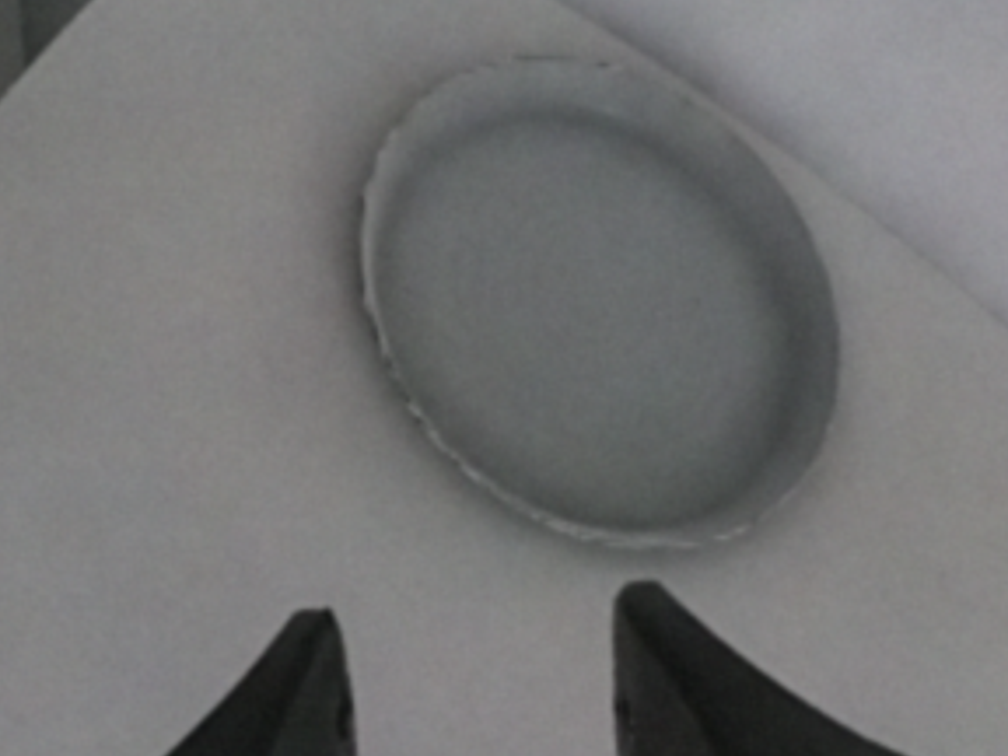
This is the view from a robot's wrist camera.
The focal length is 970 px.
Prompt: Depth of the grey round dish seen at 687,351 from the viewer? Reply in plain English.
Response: It's roughly 13.5 inches from the lens.

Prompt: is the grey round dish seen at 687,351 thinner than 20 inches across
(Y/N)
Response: Y

